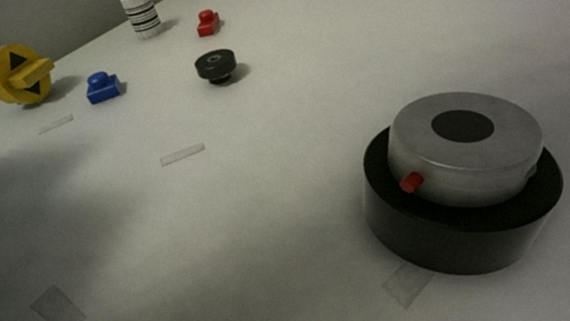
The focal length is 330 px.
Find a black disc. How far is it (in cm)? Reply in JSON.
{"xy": [216, 66], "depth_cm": 24.8}
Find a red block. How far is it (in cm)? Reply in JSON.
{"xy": [211, 24], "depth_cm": 34.8}
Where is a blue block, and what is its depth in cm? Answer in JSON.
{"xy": [99, 82], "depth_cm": 28.7}
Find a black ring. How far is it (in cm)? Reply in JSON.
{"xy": [468, 202], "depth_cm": 10.3}
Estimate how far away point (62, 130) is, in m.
0.274
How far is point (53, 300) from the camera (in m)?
0.150
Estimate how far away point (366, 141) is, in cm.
17.8
